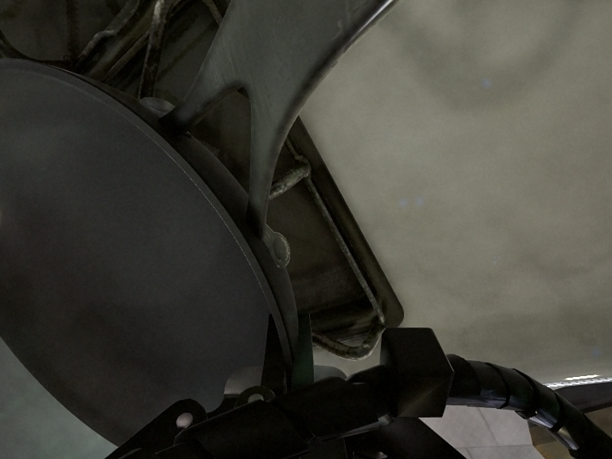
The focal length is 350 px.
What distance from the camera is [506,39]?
13.0 centimetres

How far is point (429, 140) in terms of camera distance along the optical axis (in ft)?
0.51

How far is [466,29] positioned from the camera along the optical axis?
0.437 feet

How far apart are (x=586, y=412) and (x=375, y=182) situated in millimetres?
338

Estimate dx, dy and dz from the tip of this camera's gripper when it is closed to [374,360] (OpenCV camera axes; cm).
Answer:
(4.7, 3.8, 6.9)

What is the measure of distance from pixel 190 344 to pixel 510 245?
0.597ft

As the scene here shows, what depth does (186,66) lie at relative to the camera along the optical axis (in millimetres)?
203

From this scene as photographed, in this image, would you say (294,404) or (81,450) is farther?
(81,450)

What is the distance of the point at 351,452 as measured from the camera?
9.7 centimetres

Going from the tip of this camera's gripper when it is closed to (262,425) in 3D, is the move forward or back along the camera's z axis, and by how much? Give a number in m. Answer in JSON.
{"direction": "back", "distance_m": 0.087}

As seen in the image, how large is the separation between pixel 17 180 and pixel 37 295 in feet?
0.25

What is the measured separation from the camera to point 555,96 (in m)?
0.13

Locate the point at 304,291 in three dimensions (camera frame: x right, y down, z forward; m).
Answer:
(-0.001, 0.043, 0.240)

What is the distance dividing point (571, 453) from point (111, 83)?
29.0cm

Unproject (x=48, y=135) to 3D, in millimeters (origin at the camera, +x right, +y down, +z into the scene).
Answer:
(-128, -46, 172)

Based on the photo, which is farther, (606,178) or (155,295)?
(155,295)

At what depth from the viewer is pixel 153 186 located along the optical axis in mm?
169

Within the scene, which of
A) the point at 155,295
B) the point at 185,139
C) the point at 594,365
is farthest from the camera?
the point at 155,295

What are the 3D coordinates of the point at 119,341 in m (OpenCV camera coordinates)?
(-0.125, 0.075, 0.232)

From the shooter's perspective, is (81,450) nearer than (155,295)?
No

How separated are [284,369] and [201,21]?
18.4 cm

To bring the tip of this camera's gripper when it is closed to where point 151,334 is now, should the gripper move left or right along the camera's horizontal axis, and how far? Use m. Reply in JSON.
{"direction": "left", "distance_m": 0.093}

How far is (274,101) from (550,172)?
0.13 meters

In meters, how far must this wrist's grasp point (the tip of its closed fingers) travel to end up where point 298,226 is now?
0.09

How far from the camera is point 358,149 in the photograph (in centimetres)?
16.7

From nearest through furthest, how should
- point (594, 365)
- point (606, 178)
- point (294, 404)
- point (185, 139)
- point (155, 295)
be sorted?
1. point (294, 404)
2. point (185, 139)
3. point (606, 178)
4. point (594, 365)
5. point (155, 295)

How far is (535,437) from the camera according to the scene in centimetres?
34.0
